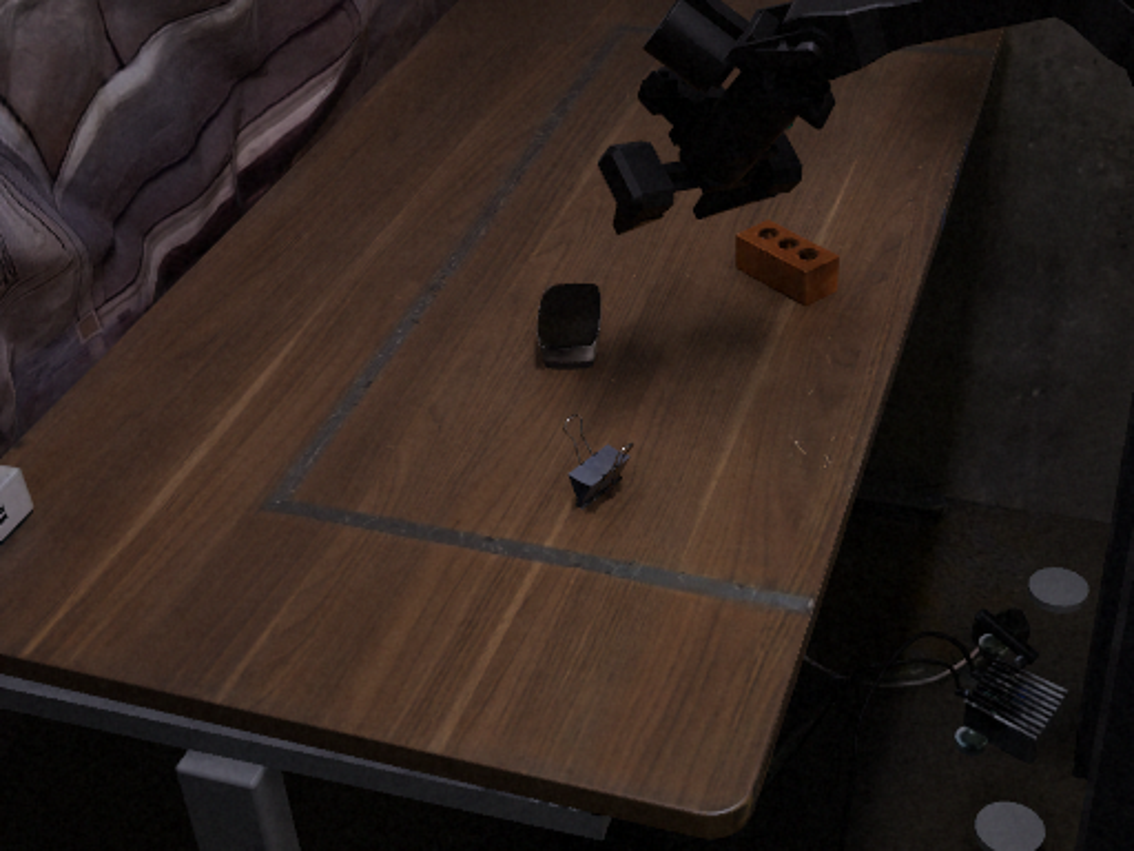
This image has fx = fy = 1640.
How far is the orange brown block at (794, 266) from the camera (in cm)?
164.0
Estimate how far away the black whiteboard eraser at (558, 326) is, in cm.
151.4
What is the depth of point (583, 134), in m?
1.918
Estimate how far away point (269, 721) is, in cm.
118.5
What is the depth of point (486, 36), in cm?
217.4
